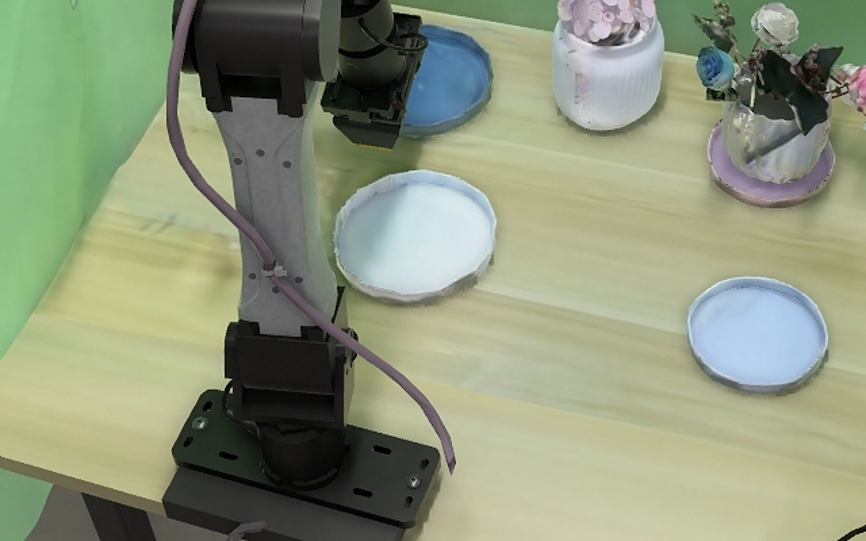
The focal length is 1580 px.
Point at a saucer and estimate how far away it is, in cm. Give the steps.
Location: (391, 244)
Edges: (332, 236), (494, 236)
Span in pixels = 494 - 332 = 162 px
True span ≈ 14.1 cm
Distance = focal length · true span / span in pixels = 1580 · 14.1 / 162 = 137.5 cm
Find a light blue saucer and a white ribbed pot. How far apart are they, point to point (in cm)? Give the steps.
Light blue saucer: pixel (790, 346), depth ≈ 127.5 cm
White ribbed pot: pixel (586, 50), depth ≈ 138.4 cm
Gap across the image ≈ 29.7 cm
Depth gap = 138.4 - 127.5 = 10.9 cm
Total distance = √(gap across the image² + depth gap²) = √(29.7² + 10.9²) = 31.6 cm
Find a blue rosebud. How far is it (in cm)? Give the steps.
Location: (712, 62)
Edges: (703, 85), (733, 63)
Span in pixels = √((733 - 703)² + (85 - 63)²) = 37 px
True span ≈ 3.0 cm
Distance = focal length · true span / span in pixels = 1580 · 3.0 / 37 = 128.1 cm
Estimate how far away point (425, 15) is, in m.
1.571
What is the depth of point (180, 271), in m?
1.366
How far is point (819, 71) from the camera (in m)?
1.309
